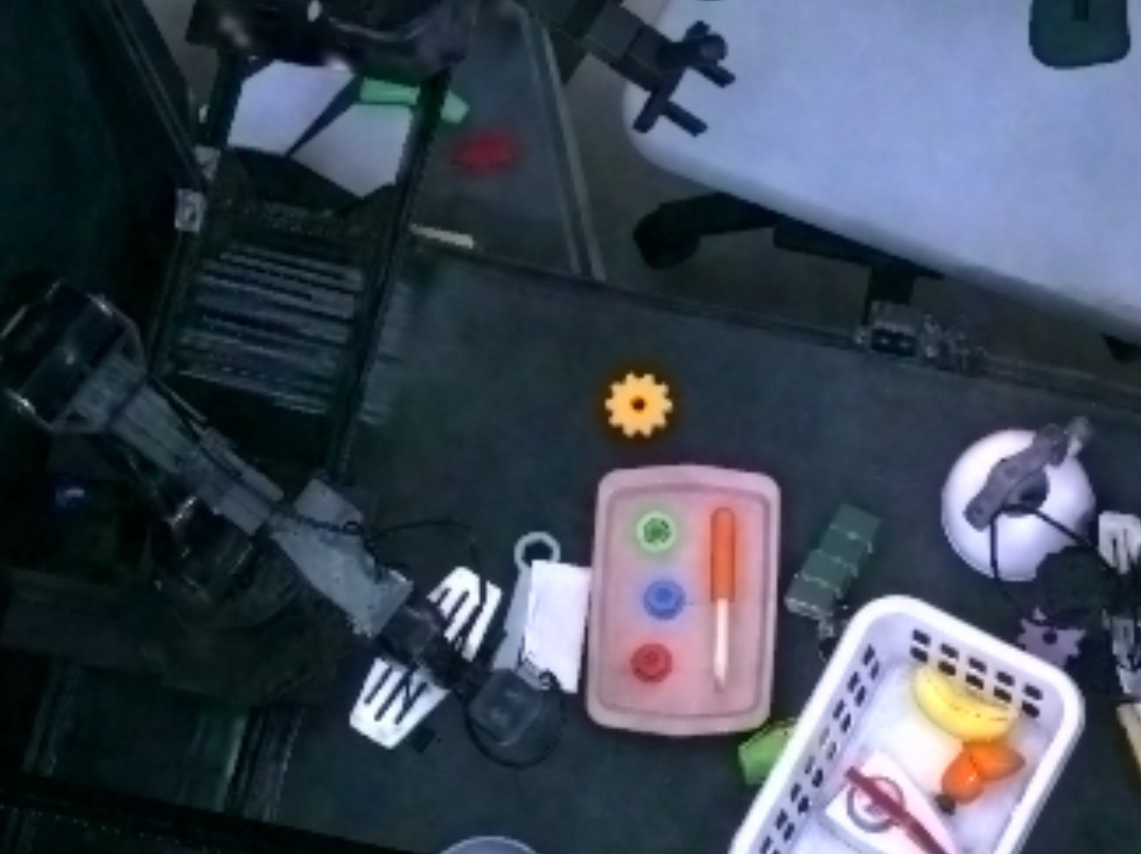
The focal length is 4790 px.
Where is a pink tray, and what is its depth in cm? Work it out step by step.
Position in the image: (757, 558)
Endpoints: (677, 734), (688, 465)
Size in pixels = √((688 - 677)² + (734 - 465)²) = 269 px
Real size ≈ 22.6 cm
Distance from the camera = focal length · real size / size in pixels = 4790 · 22.6 / 269 = 402.4 cm
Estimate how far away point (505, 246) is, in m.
4.172
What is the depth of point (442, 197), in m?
4.184
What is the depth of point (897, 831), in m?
3.842
